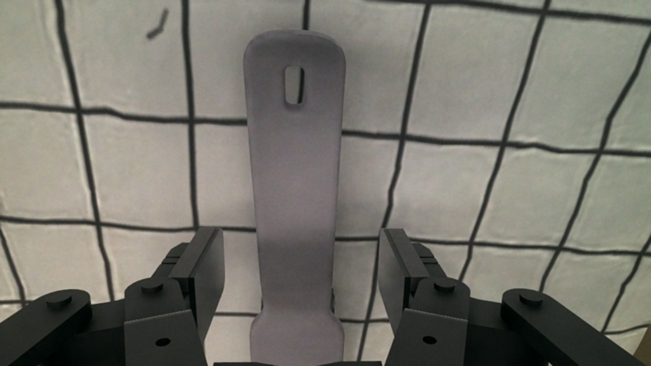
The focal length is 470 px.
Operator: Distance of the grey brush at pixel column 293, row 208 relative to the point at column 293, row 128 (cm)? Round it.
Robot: Approximately 3 centimetres.
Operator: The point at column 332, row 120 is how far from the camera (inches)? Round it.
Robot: Approximately 5 inches.
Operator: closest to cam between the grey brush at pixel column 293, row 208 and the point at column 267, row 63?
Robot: The point at column 267, row 63.
